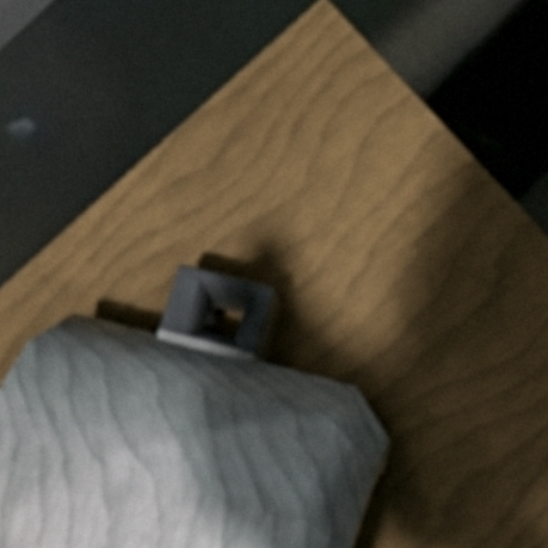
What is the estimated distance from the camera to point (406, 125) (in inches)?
10.41

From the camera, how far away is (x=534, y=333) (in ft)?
0.83

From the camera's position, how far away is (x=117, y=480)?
0.704 feet

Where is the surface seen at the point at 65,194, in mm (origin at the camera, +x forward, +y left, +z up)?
(982, 159, 60)

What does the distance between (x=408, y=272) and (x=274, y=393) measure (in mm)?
44

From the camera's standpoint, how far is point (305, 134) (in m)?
0.27

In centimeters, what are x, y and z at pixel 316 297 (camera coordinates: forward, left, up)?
(26.2, -0.9, -0.5)

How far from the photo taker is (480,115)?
3.095ft

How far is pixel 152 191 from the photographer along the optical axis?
27.0 cm

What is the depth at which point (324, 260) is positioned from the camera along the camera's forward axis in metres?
0.26

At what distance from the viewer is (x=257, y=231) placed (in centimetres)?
26.6

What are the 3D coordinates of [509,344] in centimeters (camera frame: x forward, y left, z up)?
(25.4, -4.7, -1.4)

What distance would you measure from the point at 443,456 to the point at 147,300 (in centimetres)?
6.9

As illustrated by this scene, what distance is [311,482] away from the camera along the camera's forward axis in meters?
0.21
